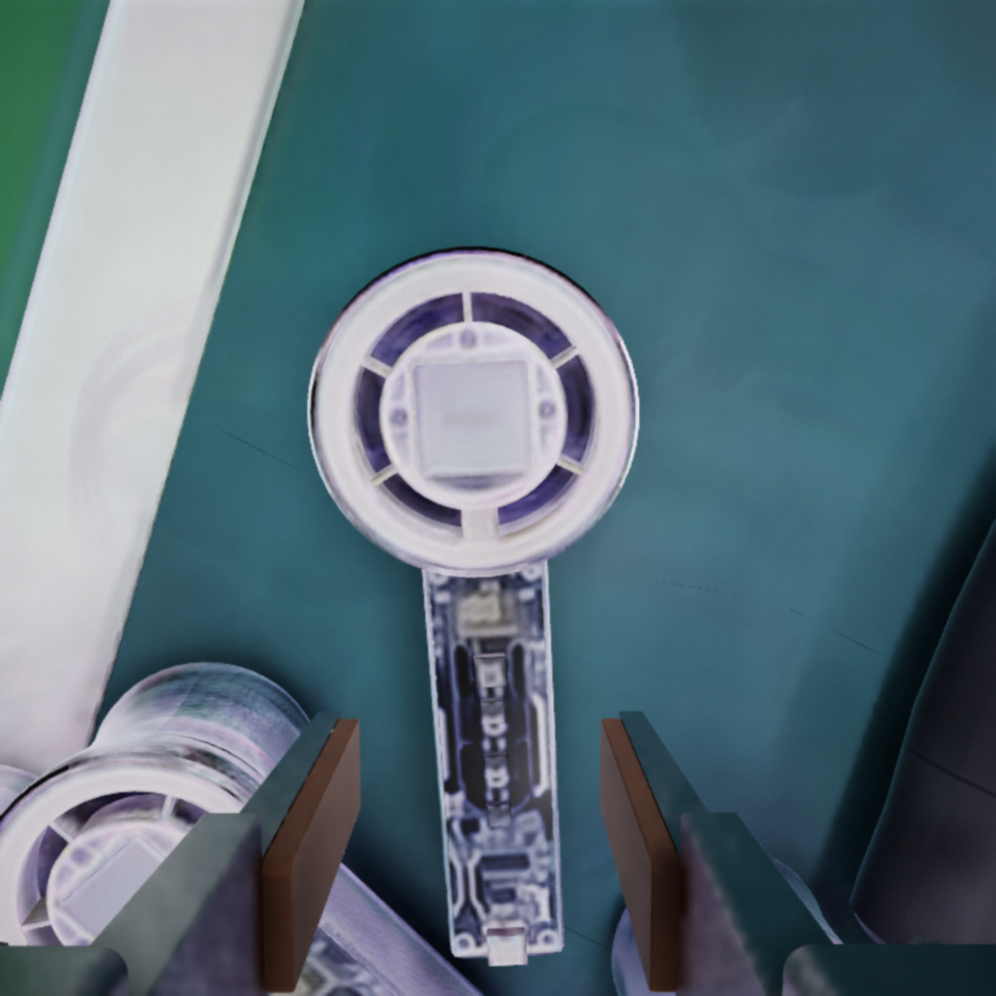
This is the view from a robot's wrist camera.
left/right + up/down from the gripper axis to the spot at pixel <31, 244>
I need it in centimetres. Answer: You'd move 11.2 cm to the left and 9.8 cm up.
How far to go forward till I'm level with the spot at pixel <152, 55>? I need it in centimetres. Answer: Looks like 7.3 cm.
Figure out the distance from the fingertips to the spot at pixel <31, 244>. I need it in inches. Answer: 6.7 in in a straight line.
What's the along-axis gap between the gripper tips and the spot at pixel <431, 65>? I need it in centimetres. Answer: Something like 7.5 cm.
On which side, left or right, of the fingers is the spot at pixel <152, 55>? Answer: Left, no doubt.
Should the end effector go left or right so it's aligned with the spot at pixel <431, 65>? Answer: Going by the photo, left.
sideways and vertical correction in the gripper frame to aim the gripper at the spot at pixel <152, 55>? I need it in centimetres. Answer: Aligning the claw with the spot at pixel <152, 55> in the gripper's own frame takes 7.7 cm to the left and 13.9 cm up.
